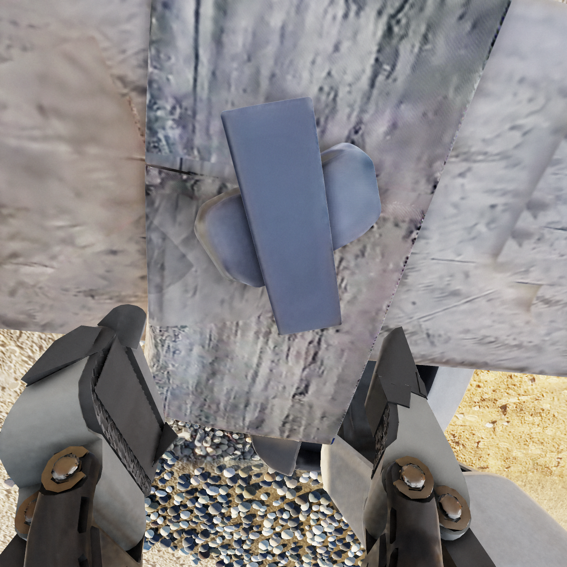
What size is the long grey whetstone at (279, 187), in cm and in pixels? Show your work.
Actual size ≈ 14.5 cm
Edges: (265, 103), (304, 331)
Apparent size = √((304 - 265)² + (331 - 103)²) = 231 px
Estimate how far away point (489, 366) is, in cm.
38.5
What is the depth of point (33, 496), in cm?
7.8
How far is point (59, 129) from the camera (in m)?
0.250
